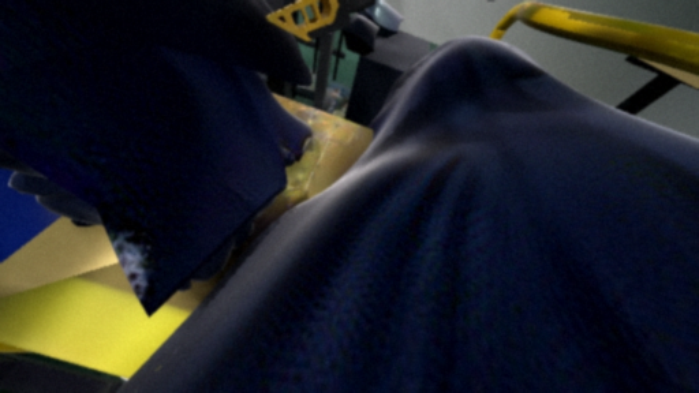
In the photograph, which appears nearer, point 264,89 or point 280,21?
point 280,21

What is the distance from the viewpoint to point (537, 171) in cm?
12.3

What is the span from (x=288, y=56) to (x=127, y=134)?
19.9 centimetres

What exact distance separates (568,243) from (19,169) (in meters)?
0.32

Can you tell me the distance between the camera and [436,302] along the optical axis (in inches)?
2.93

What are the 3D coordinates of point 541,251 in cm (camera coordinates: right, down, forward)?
(7.9, 2.3, 8.7)

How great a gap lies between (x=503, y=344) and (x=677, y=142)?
18.3 centimetres

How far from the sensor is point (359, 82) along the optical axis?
3.098ft

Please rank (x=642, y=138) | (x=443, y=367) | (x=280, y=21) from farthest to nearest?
(x=280, y=21) → (x=642, y=138) → (x=443, y=367)

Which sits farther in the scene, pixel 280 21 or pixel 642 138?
pixel 280 21

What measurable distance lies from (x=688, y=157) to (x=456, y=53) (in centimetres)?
23.8

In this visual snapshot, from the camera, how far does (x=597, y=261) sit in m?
0.08

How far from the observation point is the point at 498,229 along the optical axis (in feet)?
0.31

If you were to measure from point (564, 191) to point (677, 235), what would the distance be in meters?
0.04

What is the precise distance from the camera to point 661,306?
0.07 m

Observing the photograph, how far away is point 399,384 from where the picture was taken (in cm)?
6.1

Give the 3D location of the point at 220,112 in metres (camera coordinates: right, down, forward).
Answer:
(-0.128, -0.083, 0.209)

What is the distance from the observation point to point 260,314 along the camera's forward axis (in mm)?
99

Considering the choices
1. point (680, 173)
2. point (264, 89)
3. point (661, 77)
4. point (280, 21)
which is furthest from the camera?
point (661, 77)

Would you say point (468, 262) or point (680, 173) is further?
point (680, 173)

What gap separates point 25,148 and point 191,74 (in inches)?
4.79

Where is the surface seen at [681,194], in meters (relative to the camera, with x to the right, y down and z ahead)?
(0.155, -0.001, 0.098)

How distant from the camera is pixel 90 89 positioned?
0.14m
